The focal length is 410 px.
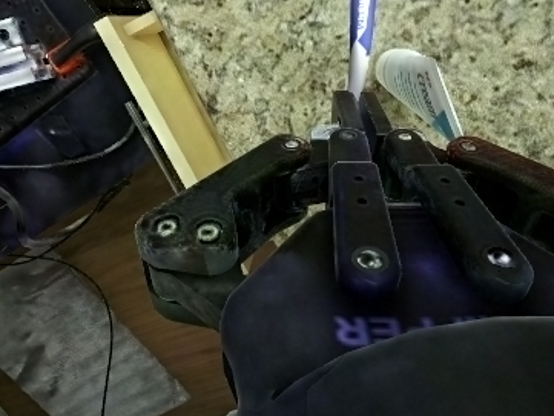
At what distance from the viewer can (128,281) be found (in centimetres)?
159.9

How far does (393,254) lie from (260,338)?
0.03m

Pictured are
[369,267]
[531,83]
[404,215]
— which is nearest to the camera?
[369,267]

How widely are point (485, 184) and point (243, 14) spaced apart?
1.011 ft

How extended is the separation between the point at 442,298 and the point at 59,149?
0.60 m

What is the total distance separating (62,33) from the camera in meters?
0.49

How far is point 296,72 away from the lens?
1.261 feet

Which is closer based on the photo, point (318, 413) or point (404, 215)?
point (318, 413)

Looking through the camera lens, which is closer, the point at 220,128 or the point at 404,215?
the point at 404,215

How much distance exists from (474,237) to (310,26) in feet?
1.08

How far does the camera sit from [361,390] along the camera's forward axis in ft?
0.15

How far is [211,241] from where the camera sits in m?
0.09

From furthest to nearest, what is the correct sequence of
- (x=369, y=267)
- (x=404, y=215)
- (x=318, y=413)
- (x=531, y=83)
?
1. (x=531, y=83)
2. (x=404, y=215)
3. (x=369, y=267)
4. (x=318, y=413)

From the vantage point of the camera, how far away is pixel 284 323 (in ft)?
0.25

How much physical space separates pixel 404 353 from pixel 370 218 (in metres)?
0.04

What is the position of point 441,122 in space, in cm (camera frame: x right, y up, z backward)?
(9.4, 5.0, -22.7)

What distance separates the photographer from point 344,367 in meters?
0.05

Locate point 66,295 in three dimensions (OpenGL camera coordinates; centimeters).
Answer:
(-80.6, -32.5, -163.8)

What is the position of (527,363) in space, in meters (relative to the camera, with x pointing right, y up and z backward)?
(0.025, -0.015, -0.042)

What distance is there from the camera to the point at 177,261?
9.2 centimetres

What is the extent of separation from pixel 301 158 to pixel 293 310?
5.2 cm

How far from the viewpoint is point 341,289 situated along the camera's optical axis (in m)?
0.08
